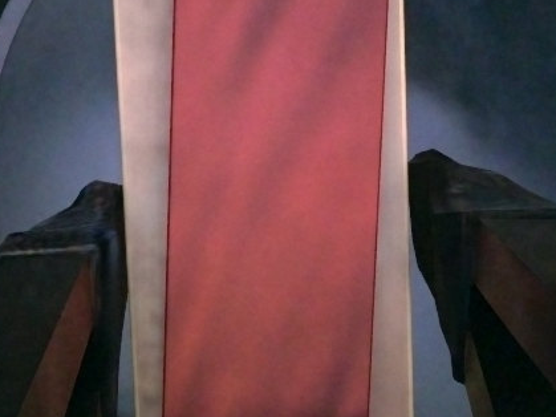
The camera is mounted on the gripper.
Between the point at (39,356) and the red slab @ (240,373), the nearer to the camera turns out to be the point at (39,356).
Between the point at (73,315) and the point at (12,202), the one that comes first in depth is the point at (73,315).
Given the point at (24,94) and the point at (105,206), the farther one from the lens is the point at (24,94).
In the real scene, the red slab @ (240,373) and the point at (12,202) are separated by 9.4 centimetres, point to point.
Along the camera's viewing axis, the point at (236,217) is 12.7 centimetres out.
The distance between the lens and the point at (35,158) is 22.4 centimetres.
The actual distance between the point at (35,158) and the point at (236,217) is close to 10.7 centimetres.
